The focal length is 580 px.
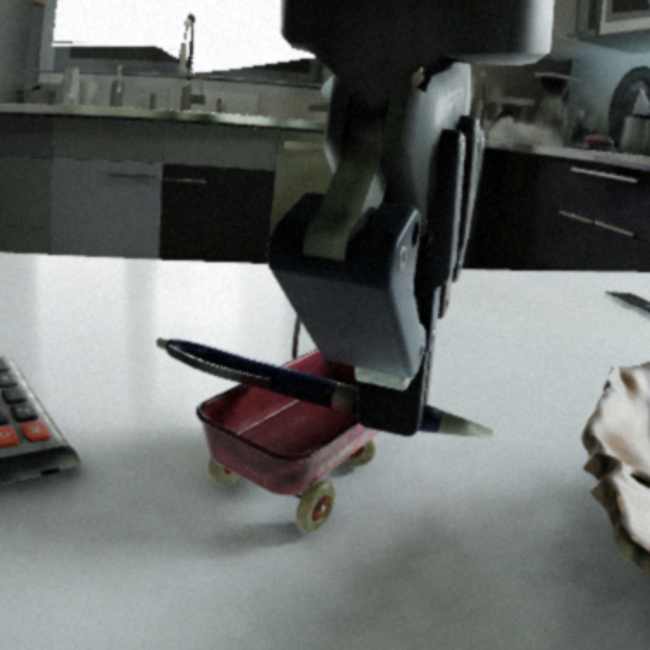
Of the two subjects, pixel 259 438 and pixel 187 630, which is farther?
pixel 259 438

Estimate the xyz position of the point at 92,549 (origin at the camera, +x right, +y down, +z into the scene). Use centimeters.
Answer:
(-8.2, 8.1, 18.6)

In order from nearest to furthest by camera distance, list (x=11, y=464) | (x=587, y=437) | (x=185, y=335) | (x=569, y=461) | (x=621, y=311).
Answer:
(x=587, y=437) < (x=11, y=464) < (x=569, y=461) < (x=185, y=335) < (x=621, y=311)

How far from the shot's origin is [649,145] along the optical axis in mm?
1580

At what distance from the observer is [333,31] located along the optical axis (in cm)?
11.7

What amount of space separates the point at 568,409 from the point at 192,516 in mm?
220

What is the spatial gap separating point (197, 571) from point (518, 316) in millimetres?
377

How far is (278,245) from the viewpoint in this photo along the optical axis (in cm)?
11.7

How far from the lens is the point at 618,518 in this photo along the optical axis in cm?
14.3

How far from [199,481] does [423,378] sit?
10.8 centimetres

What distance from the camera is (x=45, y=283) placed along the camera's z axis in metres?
0.449

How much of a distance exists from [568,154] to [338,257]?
1.978 meters

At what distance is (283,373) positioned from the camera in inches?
8.65

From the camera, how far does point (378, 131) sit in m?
0.124

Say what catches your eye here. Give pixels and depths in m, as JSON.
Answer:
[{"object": "blue pen", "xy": [307, 385], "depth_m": 0.215}]

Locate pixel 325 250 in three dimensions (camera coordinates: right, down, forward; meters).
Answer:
(0.000, -0.015, 0.115)

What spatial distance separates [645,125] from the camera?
1.555 metres

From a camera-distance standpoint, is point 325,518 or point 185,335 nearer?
point 325,518
